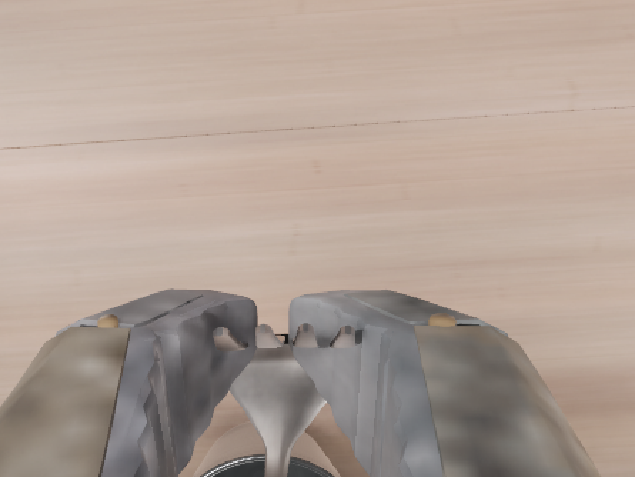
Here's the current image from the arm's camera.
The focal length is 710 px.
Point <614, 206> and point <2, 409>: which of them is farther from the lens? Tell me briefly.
It's point <614, 206>.
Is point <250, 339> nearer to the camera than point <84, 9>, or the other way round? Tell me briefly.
Point <250, 339> is nearer the lens.
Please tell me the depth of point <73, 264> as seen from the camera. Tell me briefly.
It's 27.4 cm away.
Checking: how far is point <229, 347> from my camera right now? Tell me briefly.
About 10.3 cm.
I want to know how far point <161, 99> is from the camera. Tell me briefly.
Close to 27.8 cm.
